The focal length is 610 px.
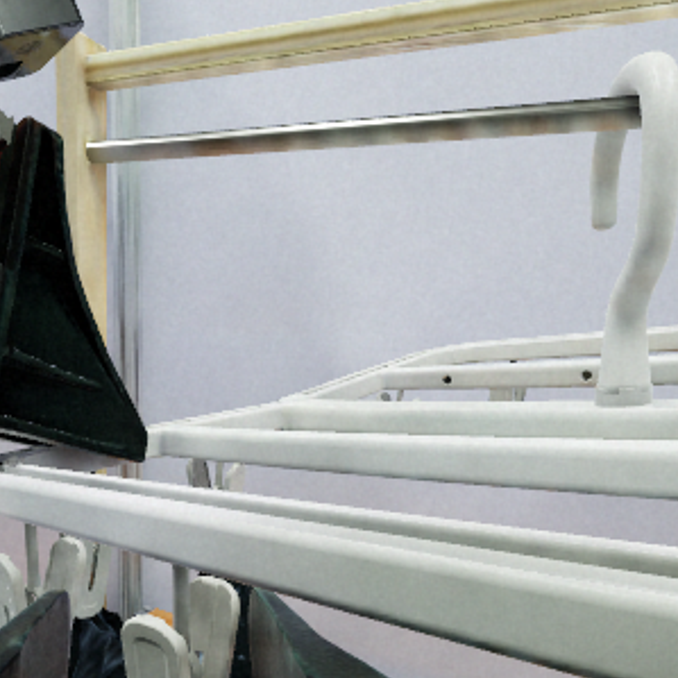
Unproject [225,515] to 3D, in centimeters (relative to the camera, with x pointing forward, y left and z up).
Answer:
(10.3, 2.0, -3.1)

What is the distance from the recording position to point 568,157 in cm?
74.1

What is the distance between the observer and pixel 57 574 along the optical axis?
17.3 cm

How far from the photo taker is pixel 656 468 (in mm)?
152

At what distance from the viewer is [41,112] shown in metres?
0.719

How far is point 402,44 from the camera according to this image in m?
0.263

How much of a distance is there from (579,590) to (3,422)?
166 mm

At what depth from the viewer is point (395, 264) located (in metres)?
0.787

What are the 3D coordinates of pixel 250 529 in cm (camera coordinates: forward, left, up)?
(9.8, 1.5, -3.2)

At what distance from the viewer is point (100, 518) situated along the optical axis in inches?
4.88

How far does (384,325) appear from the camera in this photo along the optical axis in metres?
0.793

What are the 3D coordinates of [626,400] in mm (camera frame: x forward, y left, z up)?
(241, -95, -25)

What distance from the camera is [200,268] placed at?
0.852 m
